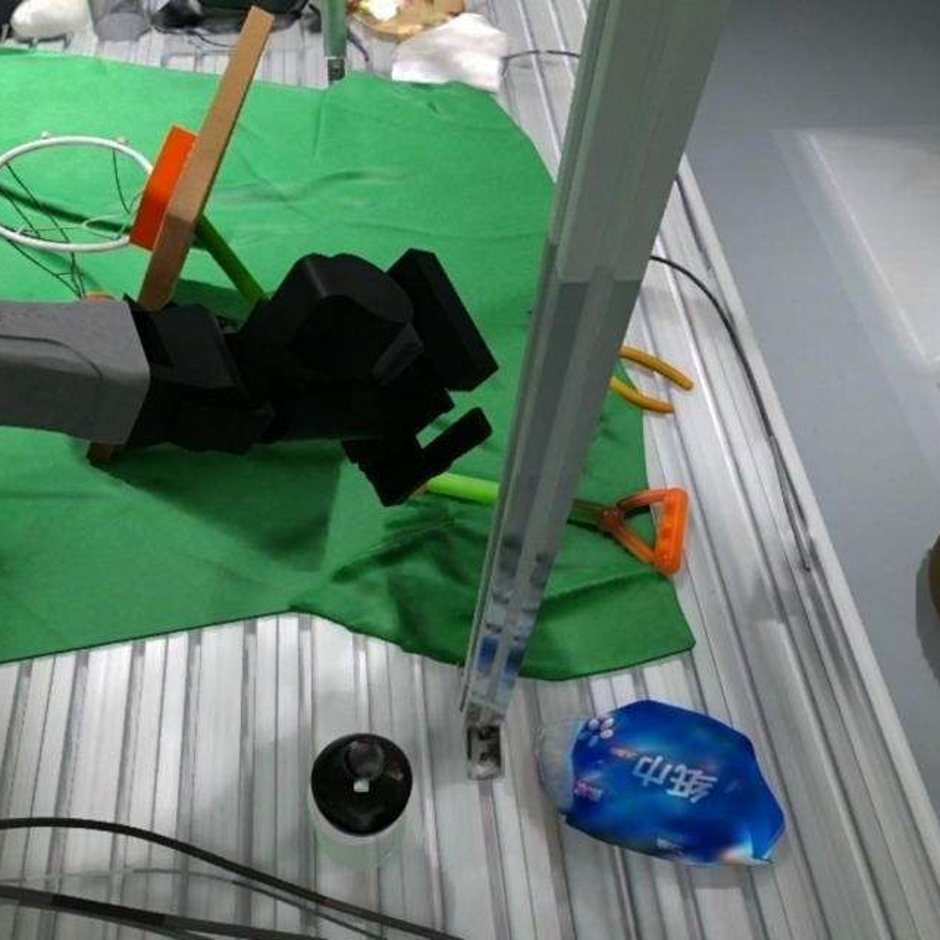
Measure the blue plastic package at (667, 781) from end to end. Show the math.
Physical size ≈ 17.9 cm
Edge pixels: (536, 744), (784, 815)
Apparent size = sqrt((784 - 536)^2 + (815 - 744)^2) = 258 px
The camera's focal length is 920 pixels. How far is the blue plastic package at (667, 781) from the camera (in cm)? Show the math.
Distance from the camera = focal length * physical size / apparent size = 920 * 17.9 / 258 = 63.8 cm
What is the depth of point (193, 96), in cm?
117.1
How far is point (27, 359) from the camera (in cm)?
44.2
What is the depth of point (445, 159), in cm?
111.1
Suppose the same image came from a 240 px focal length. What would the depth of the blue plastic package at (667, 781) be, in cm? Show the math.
Distance from the camera = focal length * physical size / apparent size = 240 * 17.9 / 258 = 16.7 cm
